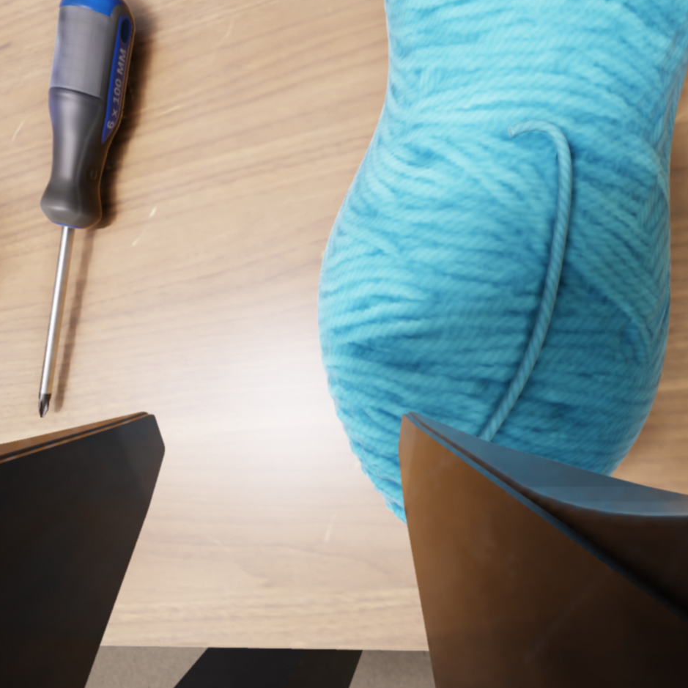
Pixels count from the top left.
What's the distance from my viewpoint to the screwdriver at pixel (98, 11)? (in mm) I'd say 248 mm.
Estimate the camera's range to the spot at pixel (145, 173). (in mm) It's about 280 mm away.
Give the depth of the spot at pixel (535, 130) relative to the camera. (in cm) Looks like 15.2 cm.
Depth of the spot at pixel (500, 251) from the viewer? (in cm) I'd estimate 14.9 cm.
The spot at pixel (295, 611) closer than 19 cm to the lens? No.
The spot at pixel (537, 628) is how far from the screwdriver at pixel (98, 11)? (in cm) The distance is about 29.7 cm.
